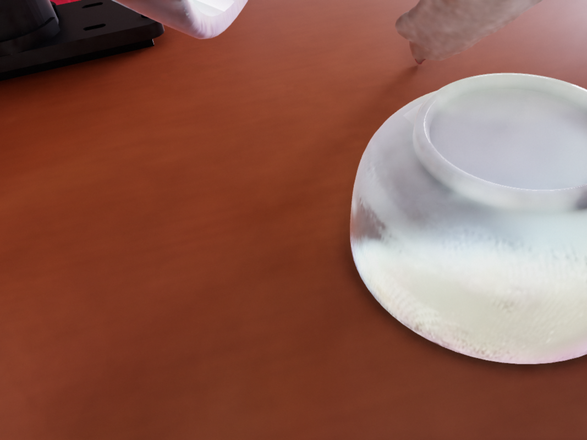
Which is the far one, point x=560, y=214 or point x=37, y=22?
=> Point x=37, y=22.
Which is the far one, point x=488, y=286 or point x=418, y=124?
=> Point x=418, y=124.
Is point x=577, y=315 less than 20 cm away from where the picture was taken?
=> Yes.
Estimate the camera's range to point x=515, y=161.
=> 15.7 cm.
